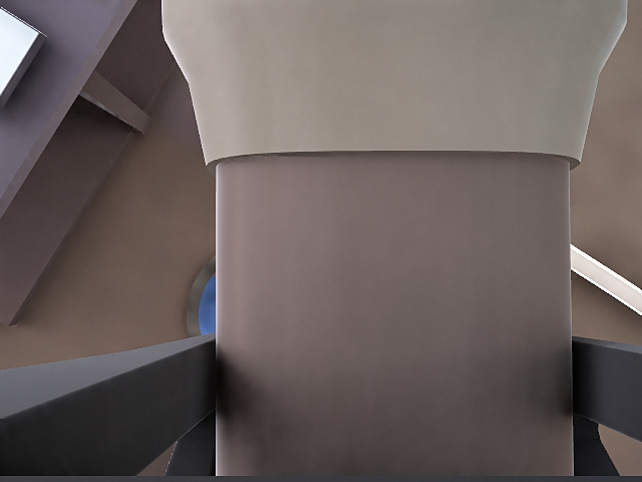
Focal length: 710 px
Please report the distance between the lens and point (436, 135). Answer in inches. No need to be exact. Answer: It's 3in away.
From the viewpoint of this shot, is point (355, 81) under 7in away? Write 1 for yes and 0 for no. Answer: 1
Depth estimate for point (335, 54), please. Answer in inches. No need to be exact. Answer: Approximately 3in.
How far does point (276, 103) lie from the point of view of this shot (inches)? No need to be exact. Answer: Its depth is about 3in.
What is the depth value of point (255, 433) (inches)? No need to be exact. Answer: 3in from the camera.
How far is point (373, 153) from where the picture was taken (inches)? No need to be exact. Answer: Close to 3in.
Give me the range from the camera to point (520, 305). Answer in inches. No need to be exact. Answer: Point (520, 305) sits about 3in away.
